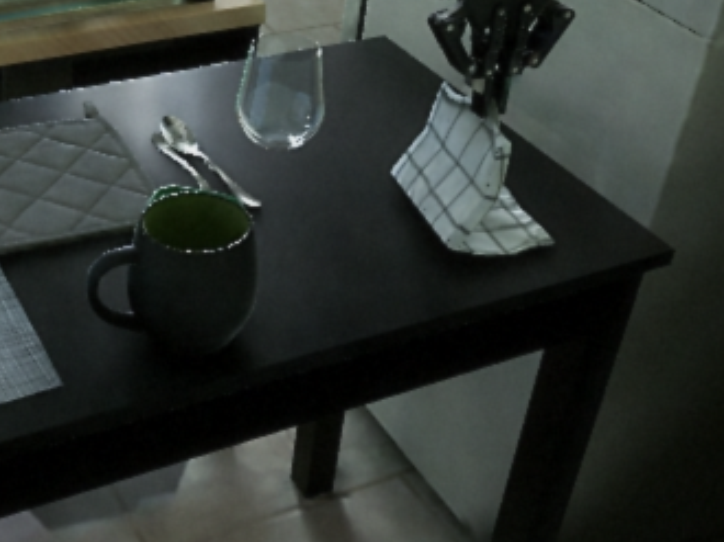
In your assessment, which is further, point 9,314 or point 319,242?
point 319,242

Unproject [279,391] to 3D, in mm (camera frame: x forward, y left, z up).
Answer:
(991, 69, -101)

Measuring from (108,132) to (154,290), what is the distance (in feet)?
1.195

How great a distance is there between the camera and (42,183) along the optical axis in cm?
110.5

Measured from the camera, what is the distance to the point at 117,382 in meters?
0.904

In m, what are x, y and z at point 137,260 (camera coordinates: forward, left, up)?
(0.889, 0.171, 0.008)

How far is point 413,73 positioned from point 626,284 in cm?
38.8

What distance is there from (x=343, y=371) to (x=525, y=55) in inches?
12.65

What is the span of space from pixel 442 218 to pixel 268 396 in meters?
0.246

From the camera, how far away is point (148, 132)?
1224 millimetres

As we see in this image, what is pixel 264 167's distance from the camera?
1194 mm

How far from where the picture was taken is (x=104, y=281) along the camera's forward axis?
3.302 ft

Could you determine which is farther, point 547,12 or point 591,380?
point 591,380

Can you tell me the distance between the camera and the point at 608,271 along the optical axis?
1.122m

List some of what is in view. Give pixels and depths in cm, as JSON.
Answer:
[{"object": "white checkered towel", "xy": [459, 161], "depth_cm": 111.8}, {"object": "black green mug", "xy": [176, 260], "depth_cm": 87.2}, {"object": "glass cup", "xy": [281, 84], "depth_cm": 116.0}]

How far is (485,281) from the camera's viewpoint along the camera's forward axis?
3.539 feet

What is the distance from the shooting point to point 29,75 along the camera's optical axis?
4.731 feet

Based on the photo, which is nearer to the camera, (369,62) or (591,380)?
(591,380)
